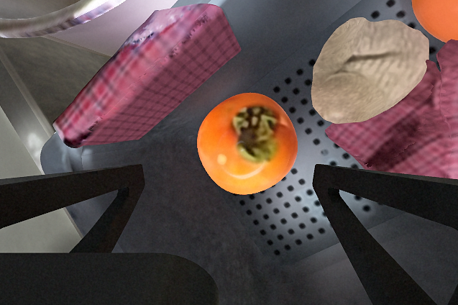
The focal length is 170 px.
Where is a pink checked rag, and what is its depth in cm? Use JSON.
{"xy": [139, 68], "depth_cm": 8.4}
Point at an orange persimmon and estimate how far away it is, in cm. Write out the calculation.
Position in the image: (257, 154)
Endpoints: (225, 99), (269, 187)
Size in the image = √((269 - 225)² + (187 - 99)²) = 98 px
Actual size ≈ 7.2 cm
Depth = focal length · actual size / size in the image = 170 · 7.2 / 98 = 12.5 cm
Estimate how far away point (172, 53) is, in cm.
8.2
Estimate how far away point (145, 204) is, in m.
0.12
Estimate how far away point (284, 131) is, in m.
0.11
